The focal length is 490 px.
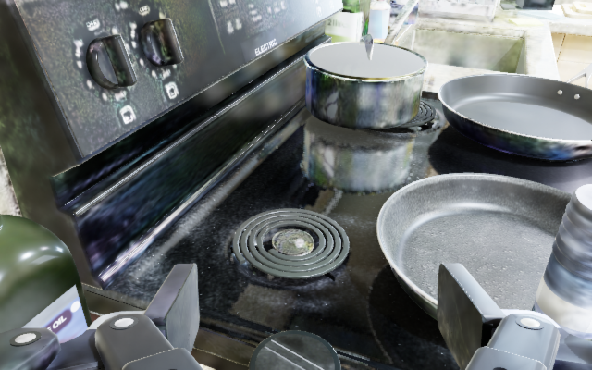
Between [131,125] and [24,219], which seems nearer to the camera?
[24,219]

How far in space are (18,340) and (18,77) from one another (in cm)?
36.3

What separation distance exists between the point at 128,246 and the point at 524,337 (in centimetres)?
48.7

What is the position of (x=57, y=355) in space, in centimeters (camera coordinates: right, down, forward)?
(-5.1, 3.6, 10.4)

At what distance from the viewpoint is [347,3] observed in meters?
1.18

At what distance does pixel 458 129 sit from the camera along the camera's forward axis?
0.82 metres

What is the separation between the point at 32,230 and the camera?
29.0cm

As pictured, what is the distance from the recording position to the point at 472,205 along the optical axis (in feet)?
2.02

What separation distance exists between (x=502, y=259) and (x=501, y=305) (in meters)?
0.07

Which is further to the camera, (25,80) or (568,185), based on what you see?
(568,185)

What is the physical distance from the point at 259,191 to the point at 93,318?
264 mm

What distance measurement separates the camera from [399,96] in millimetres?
809

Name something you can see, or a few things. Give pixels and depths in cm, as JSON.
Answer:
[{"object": "steel pot", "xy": [339, 94], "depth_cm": 80.9}, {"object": "frying pan", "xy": [479, 106], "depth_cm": 93.9}, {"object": "bottle", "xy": [561, 312], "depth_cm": 19.9}]

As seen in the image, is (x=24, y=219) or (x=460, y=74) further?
(x=460, y=74)

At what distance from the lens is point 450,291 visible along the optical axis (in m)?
0.14

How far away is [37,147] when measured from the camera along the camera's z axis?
16.90 inches

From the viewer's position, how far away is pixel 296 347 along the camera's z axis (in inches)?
11.76

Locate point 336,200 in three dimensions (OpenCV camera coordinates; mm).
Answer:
(55, 21, 665)
